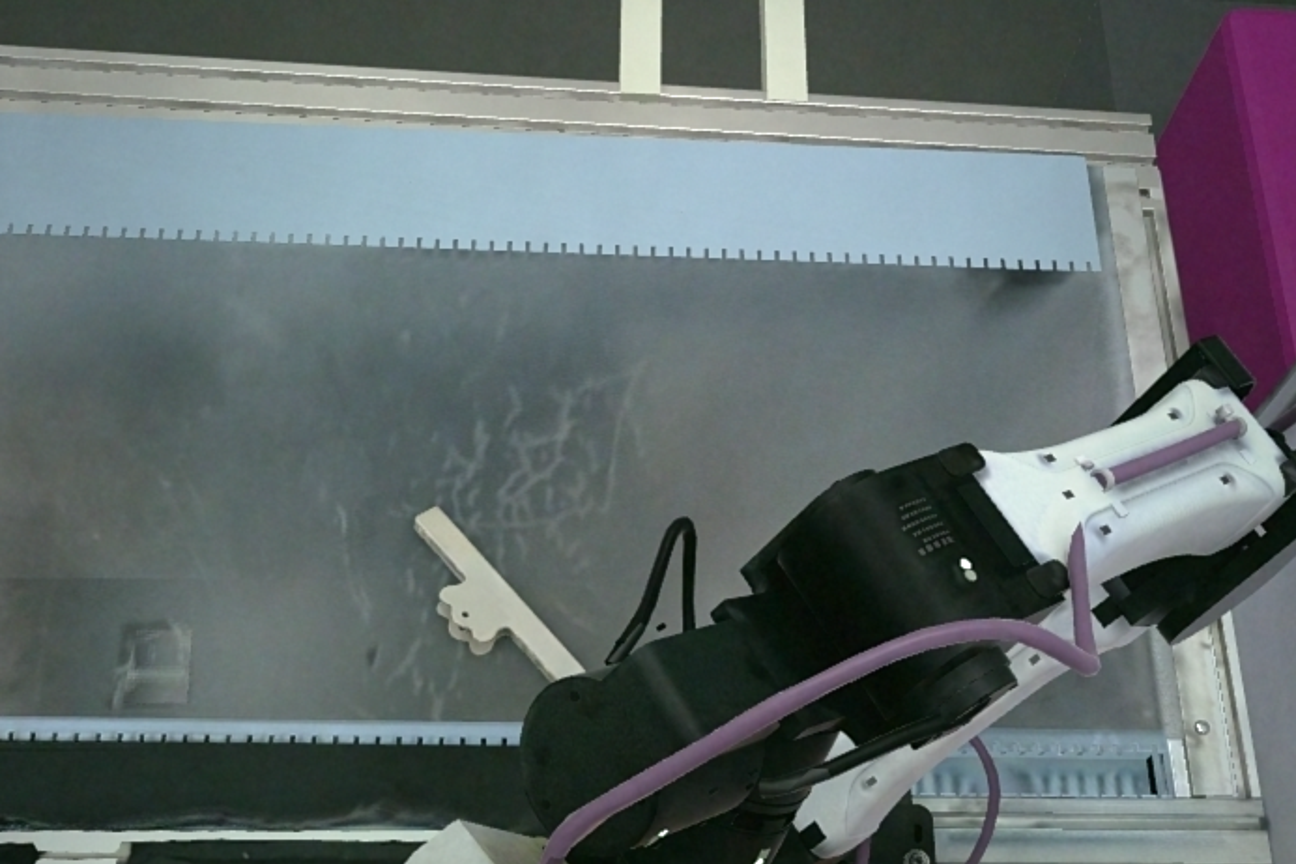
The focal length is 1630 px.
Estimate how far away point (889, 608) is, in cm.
52.7
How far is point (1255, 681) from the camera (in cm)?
101.8
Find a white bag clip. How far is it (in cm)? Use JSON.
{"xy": [460, 604], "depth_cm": 99.6}
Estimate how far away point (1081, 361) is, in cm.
113.4
